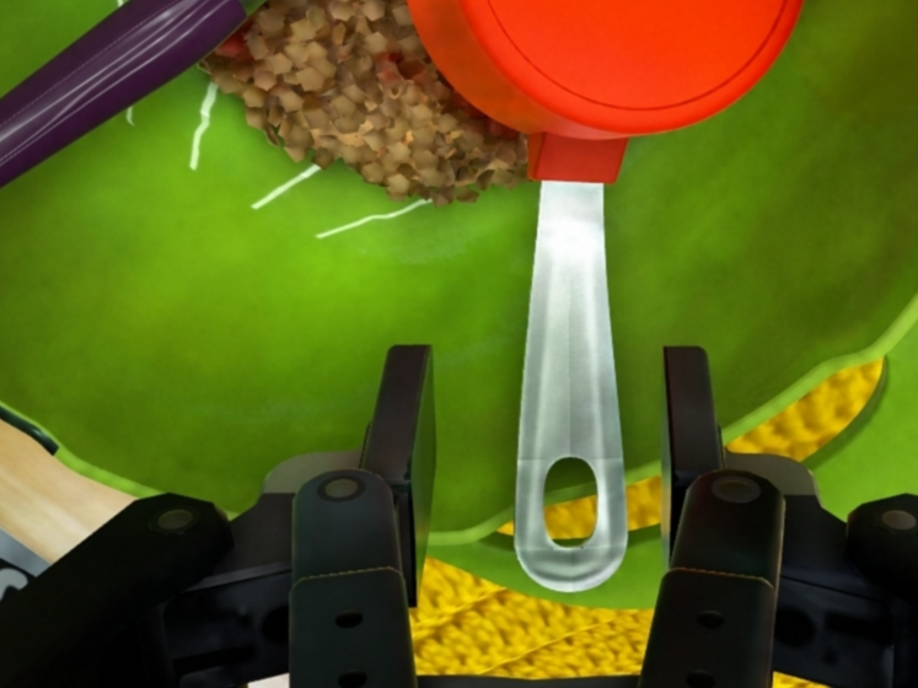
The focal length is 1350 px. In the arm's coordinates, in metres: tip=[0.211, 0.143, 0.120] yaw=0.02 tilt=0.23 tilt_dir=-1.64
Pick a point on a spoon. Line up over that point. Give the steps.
Spoon: at (151, 28)
Spot straight below the gripper: (555, 288)
Gap right in the picture ≈ -0.062 m
Gap up in the picture ≈ 0.046 m
Picture right, in the arm's axes = (cos(yaw), sin(yaw)) = (cos(0.02), sin(0.02)) = (1.000, 0.020)
Picture up, in the arm's axes = (-sin(yaw), cos(yaw)) = (-0.020, 1.000)
Move = gap right * picture right + gap up * picture up = -0.062 * (1.000, 0.020) + 0.046 * (-0.020, 1.000) = (-0.063, 0.045) m
New position = tip + move = (0.211, 0.143) + (-0.063, 0.045) = (0.148, 0.188) m
Length of the move = sqrt((-0.063)^2 + 0.045^2) = 0.077 m
Lined up already (within 0.02 m)? 0.077 >= 0.02, so no
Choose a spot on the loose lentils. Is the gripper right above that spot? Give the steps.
Loose lentils: at (408, 103)
Spot straight below the gripper: (555, 288)
Gap right in the picture ≈ -0.031 m
Gap up in the picture ≈ 0.010 m
Picture right, in the arm's axes = (cos(yaw), sin(yaw)) = (cos(0.02), sin(0.02)) = (1.000, 0.020)
Picture up, in the arm's axes = (-sin(yaw), cos(yaw)) = (-0.020, 1.000)
Move = gap right * picture right + gap up * picture up = -0.031 * (1.000, 0.020) + 0.010 * (-0.020, 1.000) = (-0.031, 0.009) m
New position = tip + move = (0.211, 0.143) + (-0.031, 0.009) = (0.180, 0.152) m
Length of the move = sqrt((-0.031)^2 + 0.009^2) = 0.032 m
Lined up (within 0.02 m)? 0.032 >= 0.02, so no
